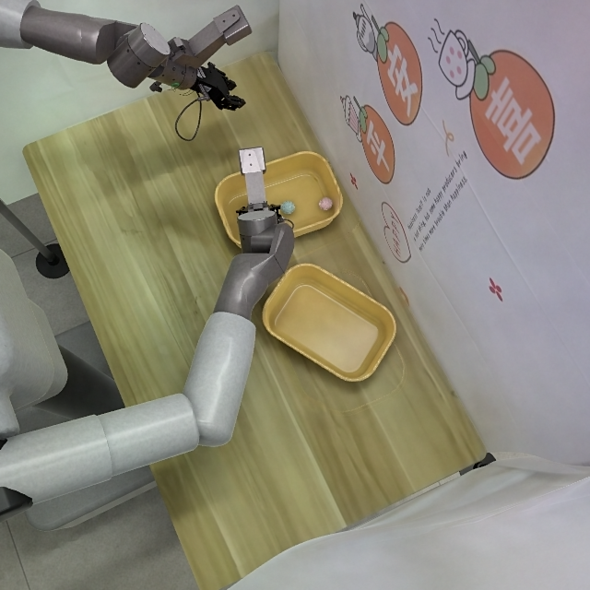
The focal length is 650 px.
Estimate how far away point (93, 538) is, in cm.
189.2
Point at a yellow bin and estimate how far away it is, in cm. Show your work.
Position in the image: (317, 299)
Edges: (275, 287), (384, 355)
Apparent size = √((384 − 275)² + (355 − 287)²) = 128 px
Physical size ≈ 25.1 cm
Distance from the camera = focal length × physical size ÷ apparent size = 650 × 25.1 ÷ 128 = 127.5 cm
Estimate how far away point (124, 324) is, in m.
1.318
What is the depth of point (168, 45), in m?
1.017
